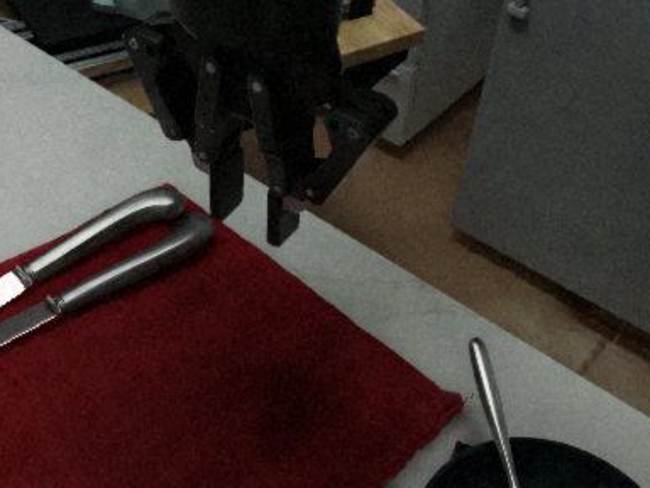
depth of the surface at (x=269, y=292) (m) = 0.540
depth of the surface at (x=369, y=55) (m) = 1.141
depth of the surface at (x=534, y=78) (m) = 1.557
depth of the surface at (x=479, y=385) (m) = 0.454
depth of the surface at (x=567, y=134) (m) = 1.575
